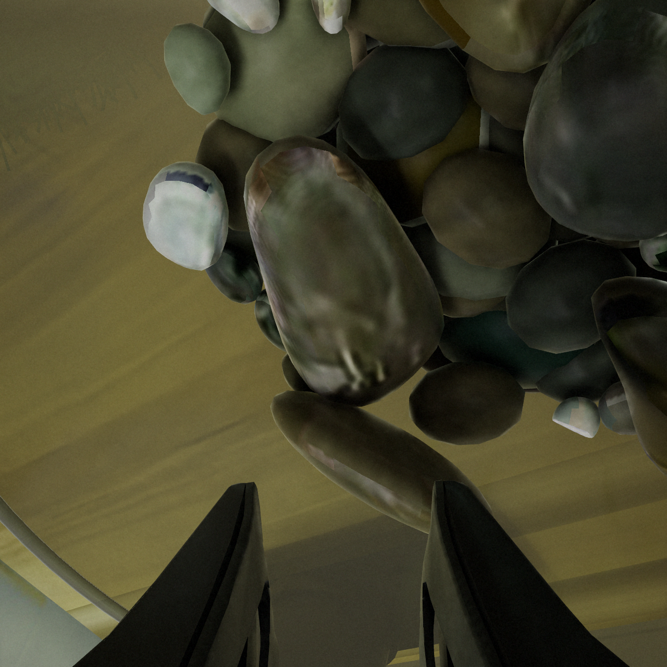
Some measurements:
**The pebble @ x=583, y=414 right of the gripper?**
yes

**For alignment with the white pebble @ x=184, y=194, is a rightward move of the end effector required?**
no

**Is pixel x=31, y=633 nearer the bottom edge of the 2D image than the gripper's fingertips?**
yes

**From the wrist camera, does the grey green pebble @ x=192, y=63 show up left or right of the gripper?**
left

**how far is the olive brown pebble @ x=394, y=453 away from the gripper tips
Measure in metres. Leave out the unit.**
0.075

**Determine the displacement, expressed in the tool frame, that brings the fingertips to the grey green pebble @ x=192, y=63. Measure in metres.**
0.029 left, 0.038 up and 0.087 forward

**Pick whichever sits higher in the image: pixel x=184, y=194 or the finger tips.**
pixel x=184, y=194

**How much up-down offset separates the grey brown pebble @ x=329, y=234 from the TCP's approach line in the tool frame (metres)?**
0.009 up

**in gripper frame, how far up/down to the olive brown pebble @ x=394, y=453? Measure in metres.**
0.040 down

